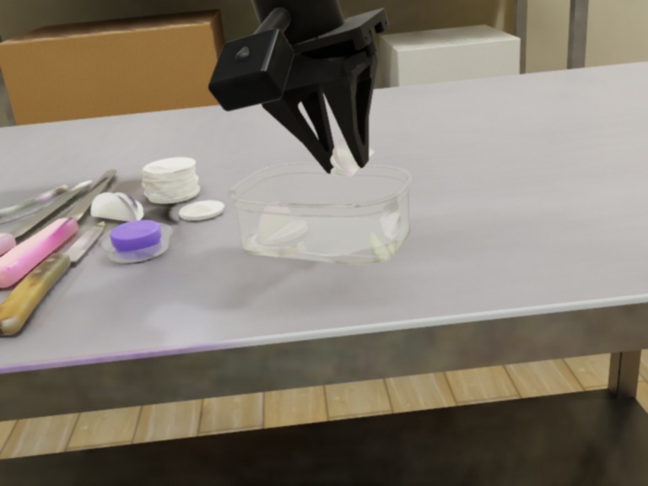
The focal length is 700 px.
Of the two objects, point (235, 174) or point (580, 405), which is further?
point (580, 405)

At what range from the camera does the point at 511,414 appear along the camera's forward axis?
4.122 feet

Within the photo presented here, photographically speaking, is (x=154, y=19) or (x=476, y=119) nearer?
(x=476, y=119)

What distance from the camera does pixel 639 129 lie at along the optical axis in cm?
76.6

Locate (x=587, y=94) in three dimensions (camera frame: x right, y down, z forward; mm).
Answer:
(352, -199, 934)

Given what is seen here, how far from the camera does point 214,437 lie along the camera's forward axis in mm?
1270

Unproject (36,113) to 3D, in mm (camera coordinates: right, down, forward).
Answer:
(-623, -281, 1519)

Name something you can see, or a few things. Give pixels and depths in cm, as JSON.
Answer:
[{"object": "wooden handled knife", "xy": [36, 286], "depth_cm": 50.1}, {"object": "small clear dish", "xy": [105, 240], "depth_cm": 57.5}, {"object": "pink handled knife", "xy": [15, 267], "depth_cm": 53.0}, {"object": "clear box", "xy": [333, 215], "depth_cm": 50.1}]

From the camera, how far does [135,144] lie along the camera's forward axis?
897 mm

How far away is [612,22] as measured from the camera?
1.927m

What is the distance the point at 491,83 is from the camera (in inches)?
41.29

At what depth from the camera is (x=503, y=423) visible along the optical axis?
123.5 centimetres

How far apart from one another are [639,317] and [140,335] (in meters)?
0.319

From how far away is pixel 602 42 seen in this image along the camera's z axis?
1.947 m

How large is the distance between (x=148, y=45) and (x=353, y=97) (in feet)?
3.688

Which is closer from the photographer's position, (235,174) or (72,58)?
(235,174)

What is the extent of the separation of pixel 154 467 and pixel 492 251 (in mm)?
894

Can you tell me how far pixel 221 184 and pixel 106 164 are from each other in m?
0.188
